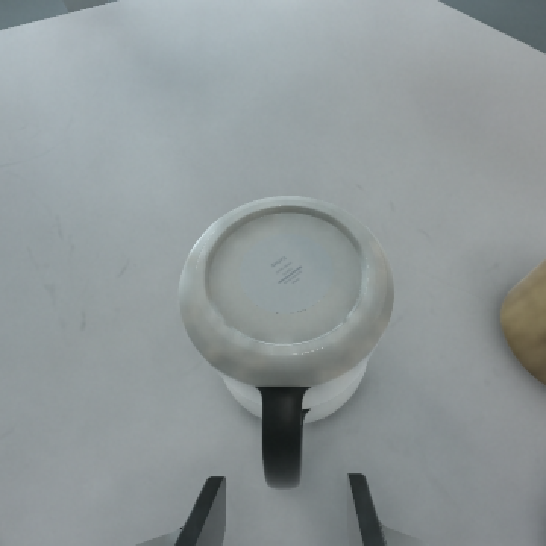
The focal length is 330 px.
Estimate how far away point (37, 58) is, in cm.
38.2
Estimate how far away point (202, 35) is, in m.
0.409
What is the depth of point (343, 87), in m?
0.353
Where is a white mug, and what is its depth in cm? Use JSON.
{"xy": [308, 334], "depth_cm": 11.8}
